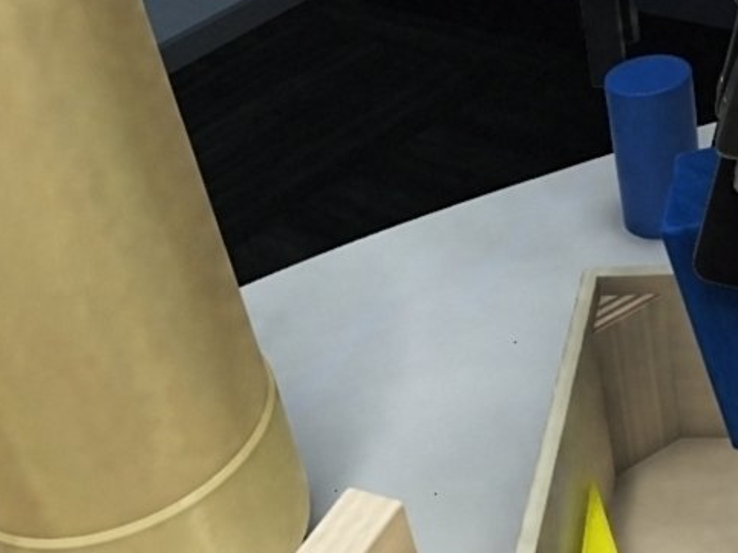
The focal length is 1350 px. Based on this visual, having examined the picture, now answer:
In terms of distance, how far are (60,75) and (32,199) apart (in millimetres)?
28

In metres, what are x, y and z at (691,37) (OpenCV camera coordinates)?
(0.496, -0.367, 2.116)

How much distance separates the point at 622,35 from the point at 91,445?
11.90 inches

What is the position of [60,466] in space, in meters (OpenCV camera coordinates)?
(-0.076, 0.047, 0.328)

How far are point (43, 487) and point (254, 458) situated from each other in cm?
5.8

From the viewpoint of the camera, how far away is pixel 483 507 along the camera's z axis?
39.3 cm

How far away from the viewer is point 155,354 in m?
0.33

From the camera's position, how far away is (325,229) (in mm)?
2035

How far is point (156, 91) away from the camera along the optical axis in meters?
0.32

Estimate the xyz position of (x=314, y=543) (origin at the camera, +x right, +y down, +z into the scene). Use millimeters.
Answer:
(-8, 38, 192)

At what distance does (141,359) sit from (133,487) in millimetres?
36

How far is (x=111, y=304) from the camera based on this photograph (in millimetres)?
312

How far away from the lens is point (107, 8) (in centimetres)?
29.6

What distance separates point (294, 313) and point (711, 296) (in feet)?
0.81

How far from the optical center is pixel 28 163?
28.9 cm

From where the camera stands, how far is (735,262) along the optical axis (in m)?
0.26

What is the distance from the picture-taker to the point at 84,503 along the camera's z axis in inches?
13.19
